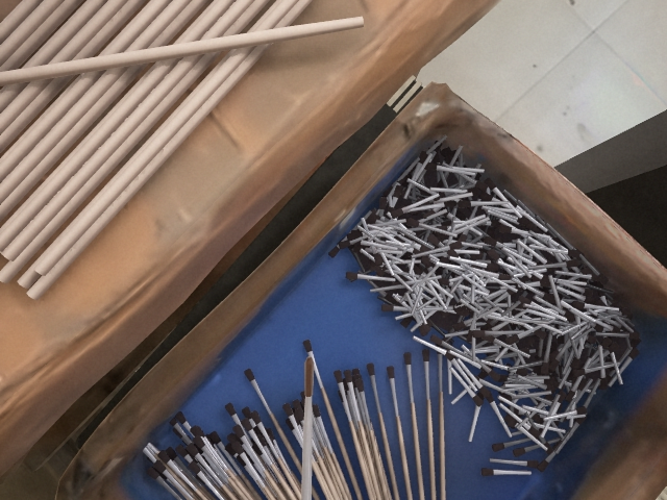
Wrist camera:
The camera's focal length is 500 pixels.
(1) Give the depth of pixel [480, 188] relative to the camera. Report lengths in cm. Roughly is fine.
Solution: 40 centimetres
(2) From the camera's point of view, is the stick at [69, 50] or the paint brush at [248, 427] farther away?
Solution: the paint brush
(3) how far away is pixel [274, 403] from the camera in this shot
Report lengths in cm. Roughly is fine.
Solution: 41 centimetres
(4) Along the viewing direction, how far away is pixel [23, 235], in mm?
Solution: 152 millimetres
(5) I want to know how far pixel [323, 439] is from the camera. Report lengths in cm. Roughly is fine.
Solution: 41 centimetres
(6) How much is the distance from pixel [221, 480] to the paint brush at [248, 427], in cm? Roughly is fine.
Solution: 5 centimetres
